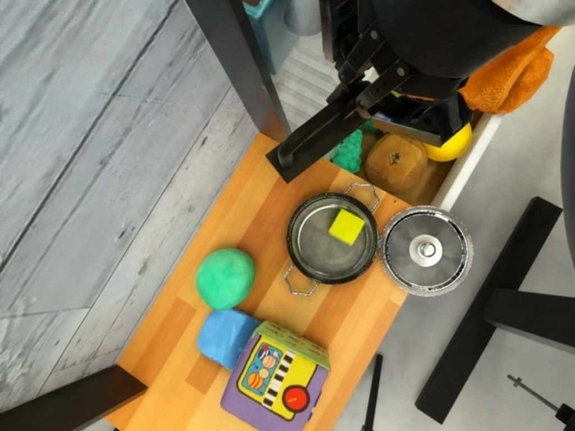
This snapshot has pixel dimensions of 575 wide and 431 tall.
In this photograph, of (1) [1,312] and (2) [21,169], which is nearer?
(2) [21,169]

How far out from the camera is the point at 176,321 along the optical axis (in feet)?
1.41

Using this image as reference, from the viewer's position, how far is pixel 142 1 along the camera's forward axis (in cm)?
20.3

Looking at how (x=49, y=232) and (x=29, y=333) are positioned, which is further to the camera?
(x=29, y=333)

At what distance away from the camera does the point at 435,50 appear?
16.2 centimetres

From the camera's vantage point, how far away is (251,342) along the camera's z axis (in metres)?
0.34

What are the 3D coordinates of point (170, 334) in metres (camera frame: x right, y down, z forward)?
(-0.139, 0.141, 0.428)

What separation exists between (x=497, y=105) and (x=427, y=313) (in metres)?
0.65

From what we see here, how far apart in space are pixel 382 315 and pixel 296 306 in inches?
3.80

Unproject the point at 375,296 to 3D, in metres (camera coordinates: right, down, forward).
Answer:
(0.099, 0.091, 0.405)

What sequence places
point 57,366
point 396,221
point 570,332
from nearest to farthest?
point 57,366 → point 396,221 → point 570,332

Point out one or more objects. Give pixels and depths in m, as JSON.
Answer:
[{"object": "colourful soft cube", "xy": [274, 374], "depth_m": 0.326}, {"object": "brown rounded block", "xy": [404, 155], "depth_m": 0.456}, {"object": "small steel pan", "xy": [312, 225], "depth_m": 0.424}, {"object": "green ball", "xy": [231, 268], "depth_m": 0.374}, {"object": "yellow block", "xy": [341, 226], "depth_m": 0.388}, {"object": "steel pot lid", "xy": [425, 237], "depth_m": 0.403}]

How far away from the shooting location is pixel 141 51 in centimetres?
22.1

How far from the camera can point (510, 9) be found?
0.12m

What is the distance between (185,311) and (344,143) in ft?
1.02

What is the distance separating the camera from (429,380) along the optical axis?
89.0 centimetres

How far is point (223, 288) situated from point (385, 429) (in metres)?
0.78

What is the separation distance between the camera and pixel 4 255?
8.25 inches
